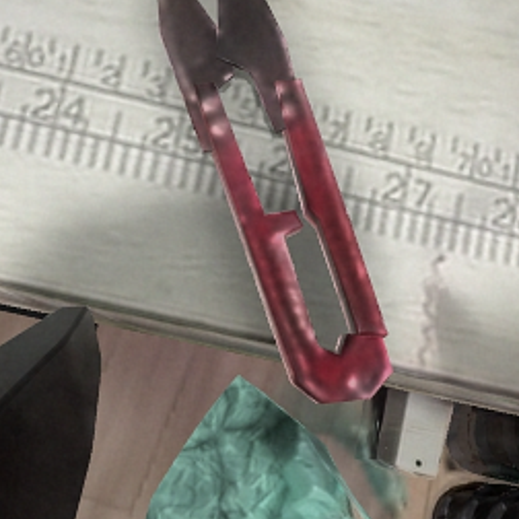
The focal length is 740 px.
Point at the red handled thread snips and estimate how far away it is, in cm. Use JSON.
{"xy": [196, 56], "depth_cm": 15.6}
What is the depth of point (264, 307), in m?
0.15
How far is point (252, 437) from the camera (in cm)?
56.5
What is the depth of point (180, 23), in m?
0.16
